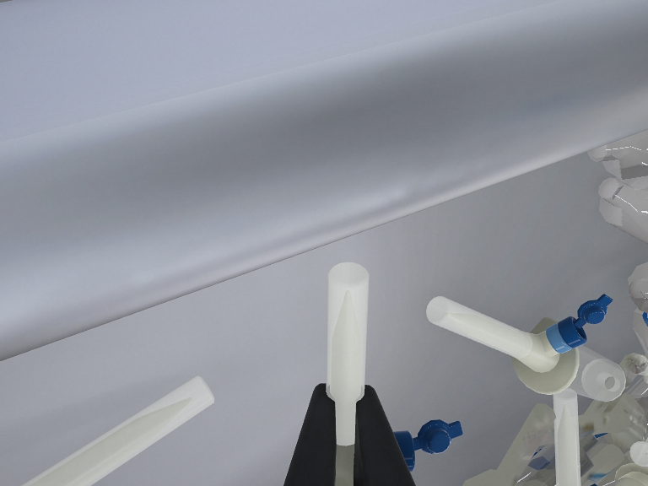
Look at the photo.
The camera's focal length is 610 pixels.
Of the drip chamber near (x=561, y=354) and point (x=369, y=442), the one sitting further away is the drip chamber near (x=561, y=354).
Of point (x=554, y=362) and point (x=329, y=442), the one sitting further away is point (x=554, y=362).
Of point (x=478, y=479) and point (x=580, y=312), the one sitting further away is point (x=478, y=479).
Of point (x=587, y=475) and point (x=543, y=385), the one sitting further away is point (x=587, y=475).
